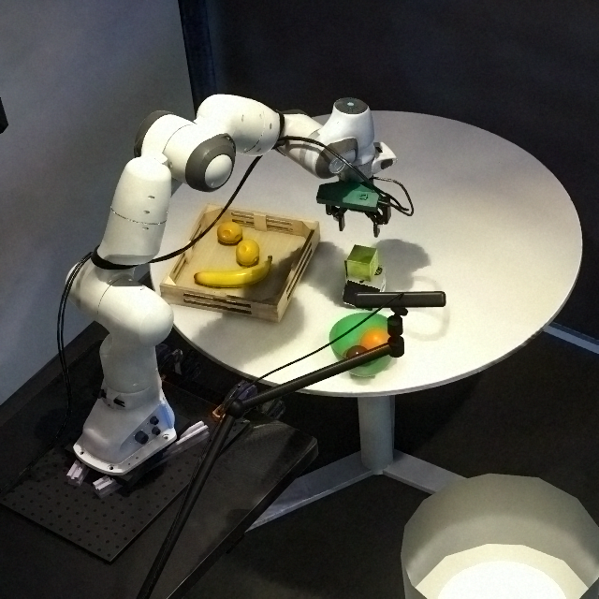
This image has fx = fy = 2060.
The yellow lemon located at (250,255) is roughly 5 centimeters across.
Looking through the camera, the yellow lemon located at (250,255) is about 470 centimeters away.
